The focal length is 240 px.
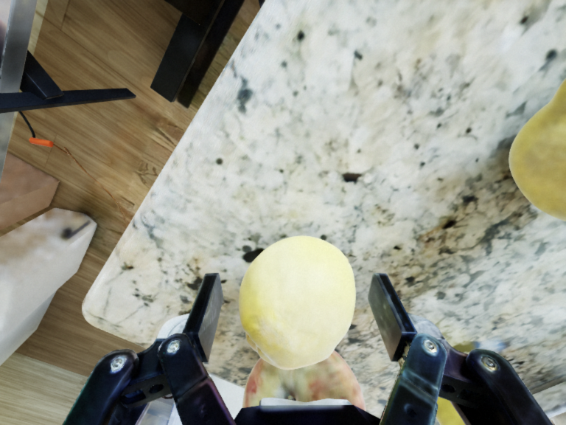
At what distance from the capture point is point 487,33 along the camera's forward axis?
9.8cm

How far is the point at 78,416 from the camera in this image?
72 mm

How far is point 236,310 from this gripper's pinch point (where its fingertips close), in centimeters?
6.5

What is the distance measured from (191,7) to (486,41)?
29.89 inches

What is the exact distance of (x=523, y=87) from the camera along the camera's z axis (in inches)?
4.25

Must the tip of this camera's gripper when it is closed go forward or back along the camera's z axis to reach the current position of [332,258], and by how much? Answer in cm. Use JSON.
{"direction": "back", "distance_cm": 3.6}

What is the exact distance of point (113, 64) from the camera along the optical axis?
87.9 centimetres

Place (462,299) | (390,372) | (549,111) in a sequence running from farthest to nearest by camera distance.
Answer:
(390,372) > (462,299) > (549,111)

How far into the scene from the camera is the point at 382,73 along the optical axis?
0.105 m

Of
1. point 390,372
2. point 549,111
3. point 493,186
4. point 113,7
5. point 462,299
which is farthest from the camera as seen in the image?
point 113,7

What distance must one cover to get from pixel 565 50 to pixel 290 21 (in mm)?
118

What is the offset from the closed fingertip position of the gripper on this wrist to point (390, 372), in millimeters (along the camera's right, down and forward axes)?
(94, 114, 73)

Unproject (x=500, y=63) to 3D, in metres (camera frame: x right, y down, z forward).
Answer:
(0.095, -0.065, 0.103)

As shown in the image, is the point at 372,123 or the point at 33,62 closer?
the point at 372,123

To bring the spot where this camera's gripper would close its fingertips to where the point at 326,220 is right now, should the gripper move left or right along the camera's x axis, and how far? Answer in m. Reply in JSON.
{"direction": "right", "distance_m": 0.018}

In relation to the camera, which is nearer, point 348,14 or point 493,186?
point 348,14

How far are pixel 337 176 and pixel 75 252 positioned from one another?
1482mm

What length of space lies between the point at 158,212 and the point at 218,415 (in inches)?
4.22

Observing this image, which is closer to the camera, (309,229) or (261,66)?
(261,66)

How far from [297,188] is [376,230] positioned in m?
0.057

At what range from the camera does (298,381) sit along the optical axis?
149 millimetres

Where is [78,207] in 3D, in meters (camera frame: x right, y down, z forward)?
(-1.007, -0.024, 1.166)

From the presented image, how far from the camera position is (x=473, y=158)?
124 mm

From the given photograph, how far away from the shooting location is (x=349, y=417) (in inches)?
2.96

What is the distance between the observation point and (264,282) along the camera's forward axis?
10.6 centimetres

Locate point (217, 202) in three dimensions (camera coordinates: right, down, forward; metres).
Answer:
(-0.037, -0.006, 0.136)

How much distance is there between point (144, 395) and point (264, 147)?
117 millimetres
